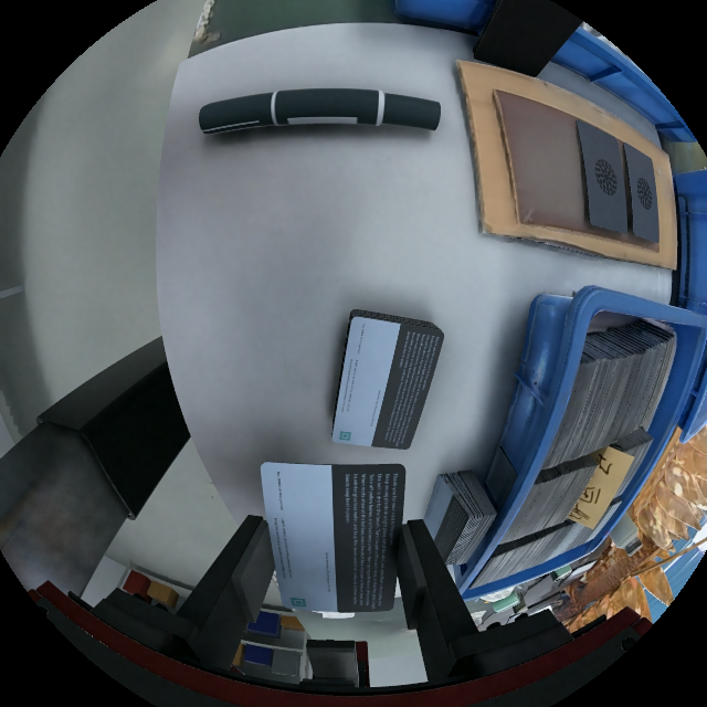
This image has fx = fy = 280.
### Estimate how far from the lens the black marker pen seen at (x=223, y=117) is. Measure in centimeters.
about 10.7 cm

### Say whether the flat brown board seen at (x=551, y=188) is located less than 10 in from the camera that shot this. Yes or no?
yes

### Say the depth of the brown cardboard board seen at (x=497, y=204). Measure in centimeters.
about 14.1 cm

